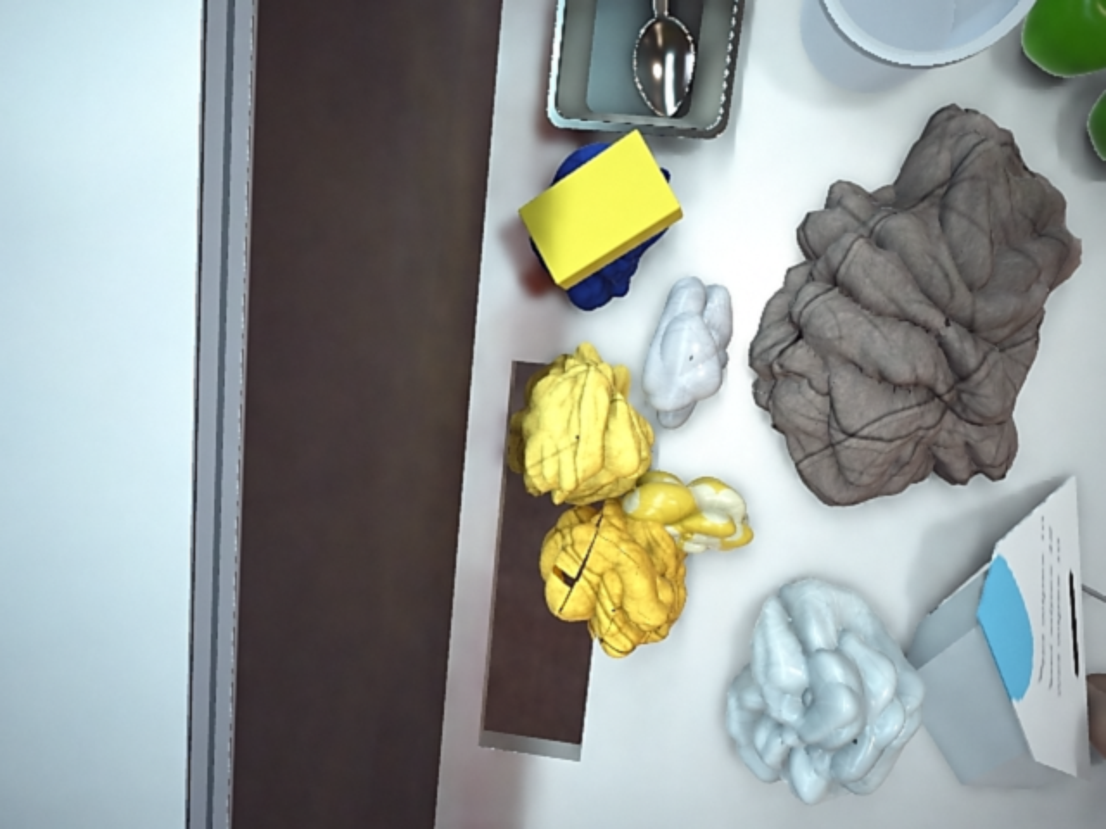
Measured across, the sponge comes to 7cm.
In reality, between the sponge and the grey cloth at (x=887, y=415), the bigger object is the grey cloth.
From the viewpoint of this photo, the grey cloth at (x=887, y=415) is 44cm away.
